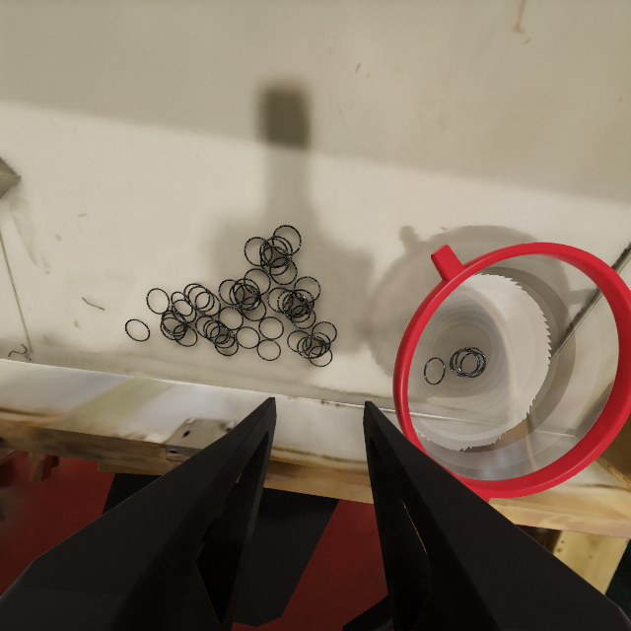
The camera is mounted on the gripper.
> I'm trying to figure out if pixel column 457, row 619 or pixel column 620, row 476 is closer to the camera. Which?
Pixel column 457, row 619
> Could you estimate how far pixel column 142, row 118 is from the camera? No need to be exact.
12 cm
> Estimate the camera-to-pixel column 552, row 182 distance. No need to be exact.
12 cm
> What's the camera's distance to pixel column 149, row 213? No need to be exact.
14 cm
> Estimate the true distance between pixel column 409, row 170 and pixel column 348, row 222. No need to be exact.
4 cm
